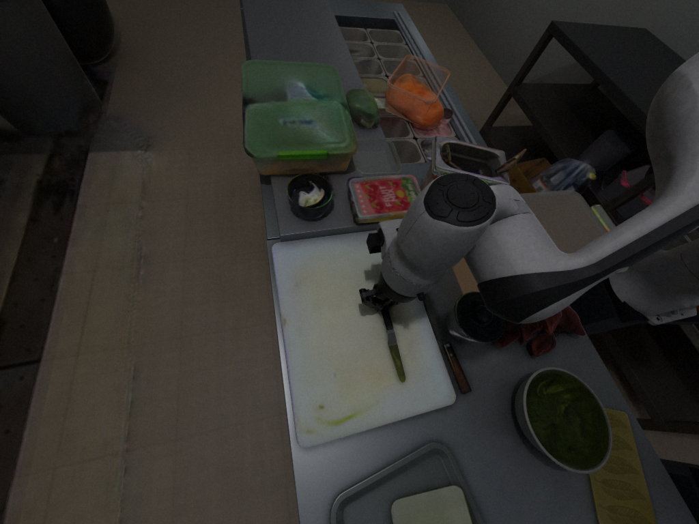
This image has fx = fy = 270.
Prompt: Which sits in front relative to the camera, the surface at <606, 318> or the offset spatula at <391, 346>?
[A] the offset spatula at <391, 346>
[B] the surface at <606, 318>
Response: [A] the offset spatula at <391, 346>

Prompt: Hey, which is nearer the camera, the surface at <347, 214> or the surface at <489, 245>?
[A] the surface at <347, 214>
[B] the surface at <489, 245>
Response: [B] the surface at <489, 245>

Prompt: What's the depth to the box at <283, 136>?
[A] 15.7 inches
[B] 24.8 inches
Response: [B] 24.8 inches

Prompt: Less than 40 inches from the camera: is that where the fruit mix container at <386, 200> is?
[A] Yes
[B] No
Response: [A] Yes

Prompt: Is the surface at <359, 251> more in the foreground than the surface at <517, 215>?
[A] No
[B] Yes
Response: [A] No

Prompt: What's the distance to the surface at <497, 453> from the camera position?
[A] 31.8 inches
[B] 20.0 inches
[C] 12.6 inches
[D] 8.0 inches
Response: [B] 20.0 inches

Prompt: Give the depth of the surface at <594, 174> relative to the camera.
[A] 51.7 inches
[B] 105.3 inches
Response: [A] 51.7 inches

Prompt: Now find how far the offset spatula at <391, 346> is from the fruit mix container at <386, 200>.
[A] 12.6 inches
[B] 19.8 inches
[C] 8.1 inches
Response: [A] 12.6 inches

